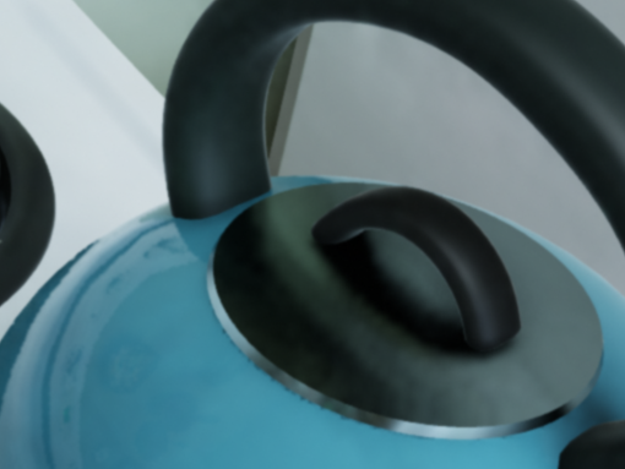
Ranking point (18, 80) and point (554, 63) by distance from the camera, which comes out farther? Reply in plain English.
Ranking point (18, 80) and point (554, 63) by depth, the farther comes out as point (18, 80).
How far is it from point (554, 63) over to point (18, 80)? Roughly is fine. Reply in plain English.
The 3D distance between point (554, 63) and point (18, 80) comes to 36 cm.
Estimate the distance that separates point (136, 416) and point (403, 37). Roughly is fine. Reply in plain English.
Taking depth into account, point (136, 416) and point (403, 37) are 55 cm apart.
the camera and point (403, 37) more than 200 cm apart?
No.
